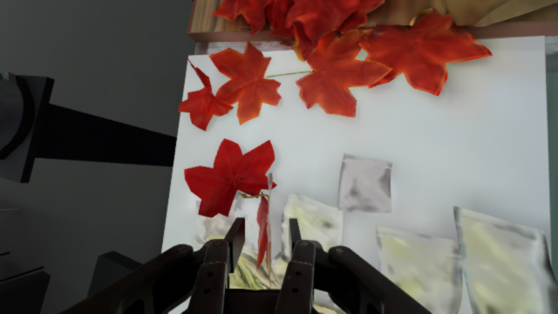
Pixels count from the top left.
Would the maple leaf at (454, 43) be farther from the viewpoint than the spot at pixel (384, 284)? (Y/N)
Y.

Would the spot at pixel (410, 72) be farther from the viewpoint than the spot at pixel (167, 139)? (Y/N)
N.

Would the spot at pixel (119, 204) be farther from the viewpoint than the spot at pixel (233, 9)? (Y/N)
Y.

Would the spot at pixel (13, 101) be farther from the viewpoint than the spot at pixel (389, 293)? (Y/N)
Y.

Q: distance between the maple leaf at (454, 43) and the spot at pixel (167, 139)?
~87.7cm.

